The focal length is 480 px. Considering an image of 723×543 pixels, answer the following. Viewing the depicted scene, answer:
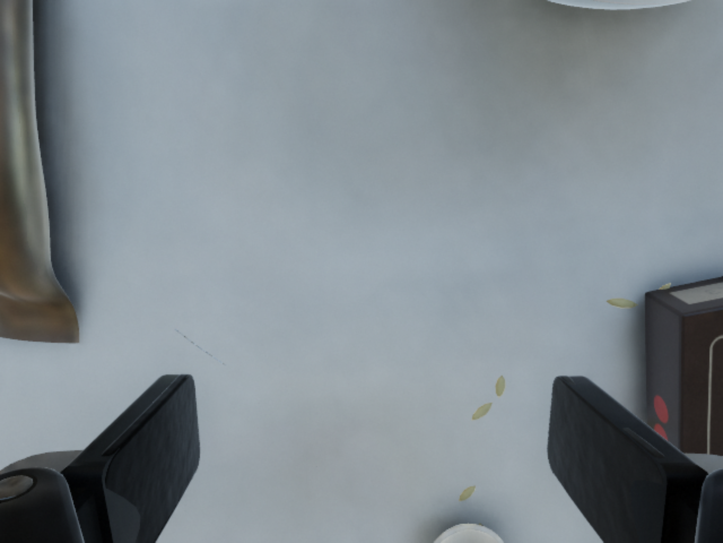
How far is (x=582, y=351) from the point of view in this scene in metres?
0.16

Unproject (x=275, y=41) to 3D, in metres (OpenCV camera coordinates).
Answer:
(-0.023, -0.062, 0.130)

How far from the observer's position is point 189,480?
10.0 centimetres

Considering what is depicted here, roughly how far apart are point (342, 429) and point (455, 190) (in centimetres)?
9.0

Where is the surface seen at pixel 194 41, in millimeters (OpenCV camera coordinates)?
(-45, -62, 130)

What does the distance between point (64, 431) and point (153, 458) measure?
0.11m

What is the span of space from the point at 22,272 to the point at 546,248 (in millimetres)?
151

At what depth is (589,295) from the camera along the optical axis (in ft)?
0.51

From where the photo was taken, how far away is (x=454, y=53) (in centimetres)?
13.2

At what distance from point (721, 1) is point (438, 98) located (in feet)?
0.26

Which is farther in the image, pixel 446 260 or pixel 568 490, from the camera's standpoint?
pixel 446 260

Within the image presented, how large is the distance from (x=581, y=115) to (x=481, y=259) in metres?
0.05

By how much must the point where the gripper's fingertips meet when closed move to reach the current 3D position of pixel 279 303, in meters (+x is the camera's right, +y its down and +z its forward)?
(-0.029, -0.019, 0.037)

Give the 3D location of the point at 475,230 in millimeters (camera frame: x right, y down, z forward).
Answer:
(35, -13, 147)

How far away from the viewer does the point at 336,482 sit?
174 millimetres

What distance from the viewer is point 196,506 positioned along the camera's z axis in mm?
177

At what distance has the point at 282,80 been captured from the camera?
13.3 centimetres

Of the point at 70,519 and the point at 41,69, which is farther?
the point at 41,69

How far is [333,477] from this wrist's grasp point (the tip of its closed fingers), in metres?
0.07

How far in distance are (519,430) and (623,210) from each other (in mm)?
81

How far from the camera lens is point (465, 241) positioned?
14.8 centimetres

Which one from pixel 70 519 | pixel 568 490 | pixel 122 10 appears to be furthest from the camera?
pixel 122 10

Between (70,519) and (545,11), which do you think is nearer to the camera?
(70,519)

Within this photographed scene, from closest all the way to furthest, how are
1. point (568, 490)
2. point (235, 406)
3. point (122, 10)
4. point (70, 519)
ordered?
point (70, 519) → point (568, 490) → point (122, 10) → point (235, 406)

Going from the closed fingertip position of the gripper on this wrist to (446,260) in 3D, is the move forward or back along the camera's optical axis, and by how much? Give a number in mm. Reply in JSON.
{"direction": "forward", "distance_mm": 33}

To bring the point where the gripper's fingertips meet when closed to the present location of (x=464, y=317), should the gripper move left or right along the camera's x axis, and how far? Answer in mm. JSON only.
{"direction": "right", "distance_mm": 31}

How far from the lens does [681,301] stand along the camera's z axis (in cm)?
14.2
